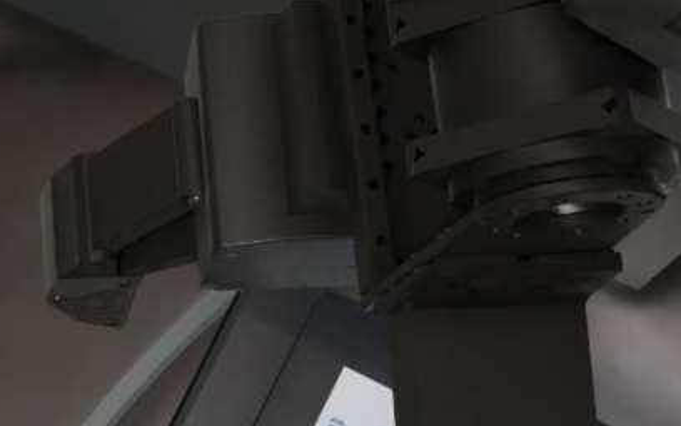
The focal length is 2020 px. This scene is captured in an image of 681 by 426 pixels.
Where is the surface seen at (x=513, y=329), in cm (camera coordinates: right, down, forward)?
(3.4, 2.3, 40.1)

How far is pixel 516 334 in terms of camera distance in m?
0.40

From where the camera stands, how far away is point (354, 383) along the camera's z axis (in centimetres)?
63.0

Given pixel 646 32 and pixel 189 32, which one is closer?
pixel 646 32

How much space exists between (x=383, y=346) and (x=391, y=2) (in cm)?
28.7

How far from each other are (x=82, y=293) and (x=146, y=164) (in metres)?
0.07

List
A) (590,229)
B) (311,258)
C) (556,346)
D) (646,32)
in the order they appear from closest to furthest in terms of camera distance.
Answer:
1. (646,32)
2. (590,229)
3. (556,346)
4. (311,258)

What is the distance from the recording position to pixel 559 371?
0.40 m

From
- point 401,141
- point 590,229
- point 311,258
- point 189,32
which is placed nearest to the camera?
point 590,229

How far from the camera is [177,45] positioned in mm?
867

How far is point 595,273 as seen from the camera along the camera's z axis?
0.39 metres

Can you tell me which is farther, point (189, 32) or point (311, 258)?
point (189, 32)

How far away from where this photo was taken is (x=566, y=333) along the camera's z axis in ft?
1.32

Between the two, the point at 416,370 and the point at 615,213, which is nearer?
the point at 615,213

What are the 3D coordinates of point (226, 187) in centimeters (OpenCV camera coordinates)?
(-2.5, -0.6, 44.5)

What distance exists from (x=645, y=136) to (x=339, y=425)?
29.7cm

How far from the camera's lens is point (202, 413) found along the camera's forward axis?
62.5 cm

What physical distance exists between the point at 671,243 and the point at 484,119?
18.87 inches

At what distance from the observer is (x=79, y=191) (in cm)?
49.3

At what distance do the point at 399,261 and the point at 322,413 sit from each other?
0.21 m

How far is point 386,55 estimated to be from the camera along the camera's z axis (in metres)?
0.43

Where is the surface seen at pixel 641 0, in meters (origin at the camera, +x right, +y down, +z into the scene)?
(0.044, -0.031, 0.297)

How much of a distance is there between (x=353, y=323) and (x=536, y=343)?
240 millimetres
